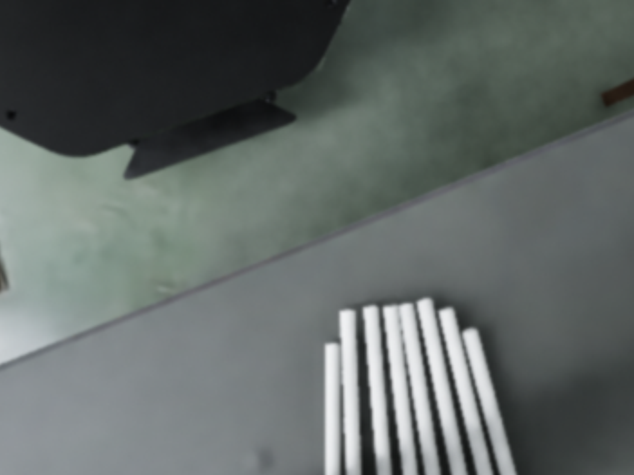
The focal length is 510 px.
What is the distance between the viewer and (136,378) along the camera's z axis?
126 millimetres

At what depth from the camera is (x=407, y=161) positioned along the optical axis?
3.027 ft

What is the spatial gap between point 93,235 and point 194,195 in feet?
0.629

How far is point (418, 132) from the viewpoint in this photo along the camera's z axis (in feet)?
3.038

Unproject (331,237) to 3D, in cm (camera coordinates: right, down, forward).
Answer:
(0.3, 0.0, 13.2)

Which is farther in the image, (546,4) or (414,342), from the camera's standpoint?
(546,4)

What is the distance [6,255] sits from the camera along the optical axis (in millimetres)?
849

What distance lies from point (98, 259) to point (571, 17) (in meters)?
0.938

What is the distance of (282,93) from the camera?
0.905 metres

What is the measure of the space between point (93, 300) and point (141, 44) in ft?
1.590

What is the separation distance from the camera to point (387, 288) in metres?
0.133

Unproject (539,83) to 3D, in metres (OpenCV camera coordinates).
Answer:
(0.387, -0.269, 0.949)

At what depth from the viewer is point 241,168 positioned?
0.894m

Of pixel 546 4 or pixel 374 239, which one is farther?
pixel 546 4

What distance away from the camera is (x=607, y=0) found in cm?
96.5

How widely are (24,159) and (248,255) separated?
428 millimetres

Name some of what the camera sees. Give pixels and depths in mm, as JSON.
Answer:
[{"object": "white tube", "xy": [481, 381], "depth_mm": 131}]

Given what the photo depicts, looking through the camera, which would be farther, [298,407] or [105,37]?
[105,37]
